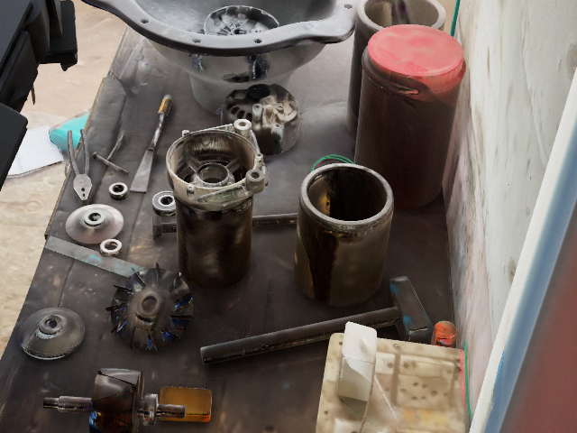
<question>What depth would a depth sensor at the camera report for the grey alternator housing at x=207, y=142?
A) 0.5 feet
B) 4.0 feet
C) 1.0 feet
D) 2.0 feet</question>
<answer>B) 4.0 feet</answer>
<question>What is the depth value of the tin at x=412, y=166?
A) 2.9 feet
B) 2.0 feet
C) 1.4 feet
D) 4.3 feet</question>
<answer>D) 4.3 feet</answer>
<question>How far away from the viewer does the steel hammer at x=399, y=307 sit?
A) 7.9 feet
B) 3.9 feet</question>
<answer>B) 3.9 feet</answer>
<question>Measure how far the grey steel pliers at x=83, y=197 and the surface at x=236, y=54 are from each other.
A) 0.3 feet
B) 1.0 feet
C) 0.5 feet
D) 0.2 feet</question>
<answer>B) 1.0 feet</answer>
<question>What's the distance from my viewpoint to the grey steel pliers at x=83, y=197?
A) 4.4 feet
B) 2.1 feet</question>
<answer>A) 4.4 feet</answer>
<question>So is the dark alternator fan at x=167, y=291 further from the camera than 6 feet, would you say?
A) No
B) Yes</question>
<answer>A) No</answer>
